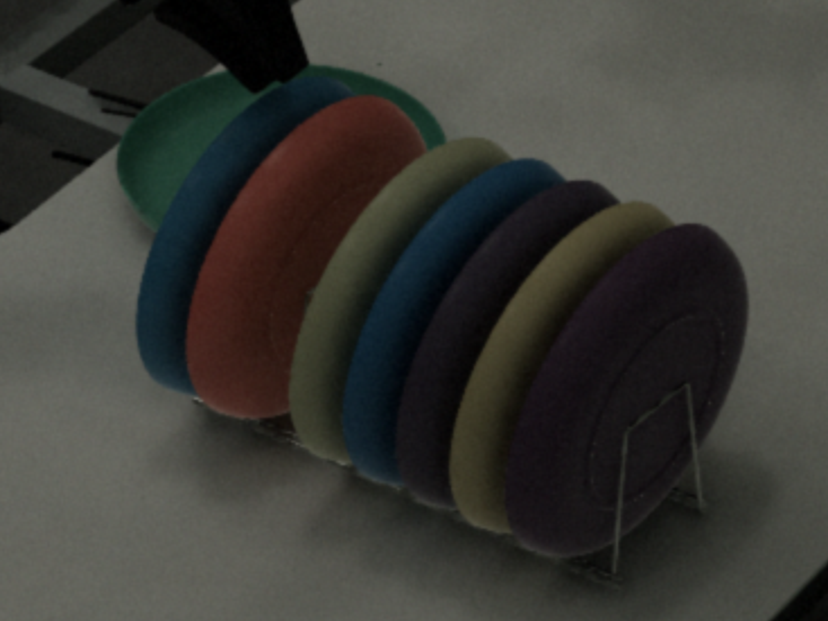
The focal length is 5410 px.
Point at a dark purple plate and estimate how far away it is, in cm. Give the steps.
Position in the image: (626, 353)
Opposite edges: (534, 550), (721, 238)
Size in pixels = sqrt((721 - 534)**2 + (550 - 238)**2) = 364 px
True size ~ 19.4 cm
Depth = focal length * true size / size in pixels = 5410 * 19.4 / 364 = 288.3 cm
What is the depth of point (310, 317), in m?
2.895
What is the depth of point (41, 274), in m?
3.178
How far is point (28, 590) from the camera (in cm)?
293.7
